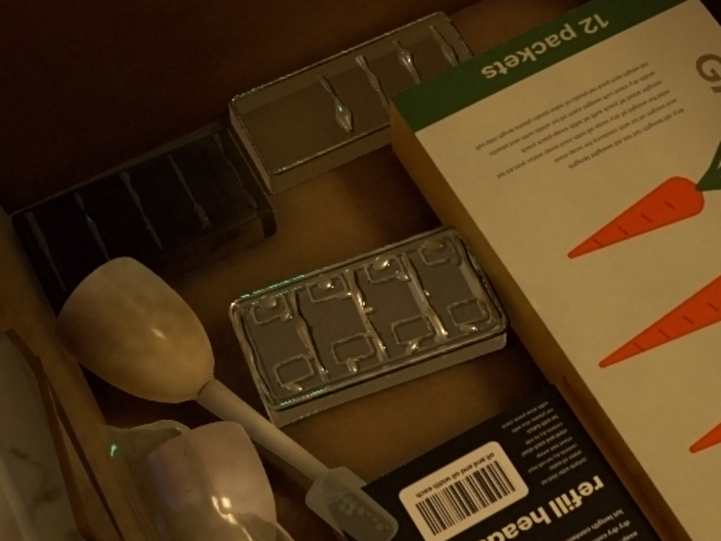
**Please compute the straight-line distance between the dark blade dispenser at pixel (131, 209) and the clear rectangular container at pixel (332, 113).
a. 312 mm b. 77 mm c. 155 mm d. 38 mm**
b.

**what is distance of the clear rectangular container at pixel (332, 113) to the camera
a. 165 mm b. 93 mm c. 295 mm d. 525 mm**
d.

**Verify: the surface at (163, 452) has smaller depth from the camera than the dark blade dispenser at pixel (131, 209).
a. Yes b. No**
a.

**What's the spatial distance between the clear blade tray at pixel (291, 351) and the surface at (113, 156)?
a. 221 mm b. 104 mm c. 998 mm d. 470 mm**
b.

**How far back from the lens is the clear blade tray at pixel (291, 351)?
a. 690 mm b. 473 mm**
b.

**Measure the straight-line distance from the surface at (156, 136) to the surface at (163, 452).
a. 226 mm b. 375 mm c. 136 mm**
c.

**From the camera, how far is the surface at (113, 156)?
a. 948 mm b. 292 mm c. 526 mm**
c.

**So how far away from us is the surface at (156, 136) in this picture?
a. 529 mm b. 69 mm c. 268 mm d. 136 mm**
a.

